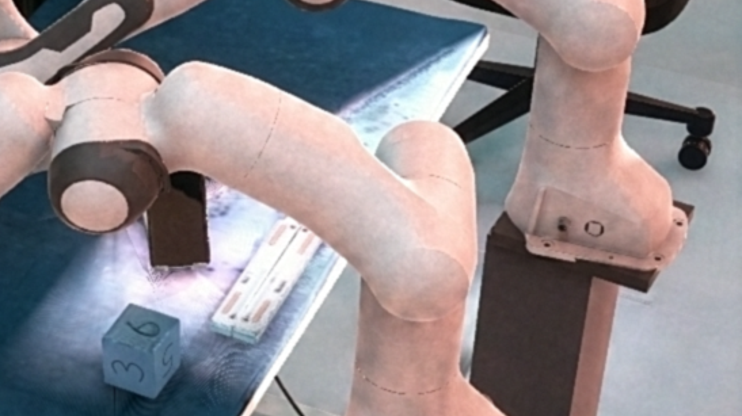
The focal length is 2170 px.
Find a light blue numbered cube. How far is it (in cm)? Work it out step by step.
Position in the image: (139, 350)
Edges: (128, 390), (154, 310)
Apparent size = √((154 - 128)² + (390 - 310)²) = 84 px
Physical size ≈ 9.8 cm
Distance = focal length × physical size / apparent size = 2170 × 9.8 / 84 = 253.2 cm
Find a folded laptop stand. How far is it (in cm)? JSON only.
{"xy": [244, 321], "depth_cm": 258.7}
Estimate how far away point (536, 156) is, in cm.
265.2
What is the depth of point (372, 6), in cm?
315.0
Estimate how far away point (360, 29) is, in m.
3.104
